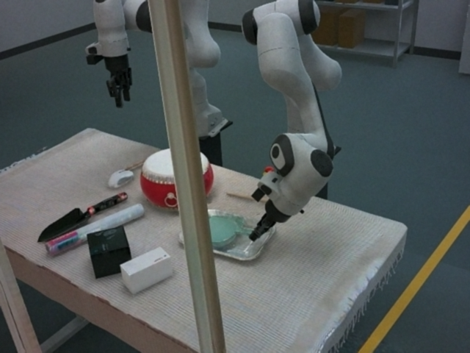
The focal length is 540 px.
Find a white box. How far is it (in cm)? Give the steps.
Location: (139, 270)
Edge pixels: (123, 281), (170, 258)
Size in the image = sqrt((170 - 123)^2 + (281 - 258)^2) = 52 px
Physical size: about 13.5 cm
Distance = focal length * physical size / size in the image = 540 * 13.5 / 52 = 140.2 cm
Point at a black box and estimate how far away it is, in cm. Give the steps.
Location: (110, 258)
Edge pixels: (104, 230), (115, 274)
Size in the image = sqrt((115 - 104)^2 + (274 - 230)^2) = 45 px
Physical size: about 13.0 cm
Distance = focal length * physical size / size in the image = 540 * 13.0 / 45 = 156.0 cm
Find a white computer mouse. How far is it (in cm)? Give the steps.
Location: (117, 181)
Edge pixels: (108, 184), (132, 172)
Size in the image = sqrt((132 - 108)^2 + (184 - 172)^2) = 27 px
Physical size: about 9.6 cm
Distance = focal length * physical size / size in the image = 540 * 9.6 / 27 = 192.0 cm
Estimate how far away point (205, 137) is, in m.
2.18
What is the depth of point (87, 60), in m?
1.68
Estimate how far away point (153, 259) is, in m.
1.42
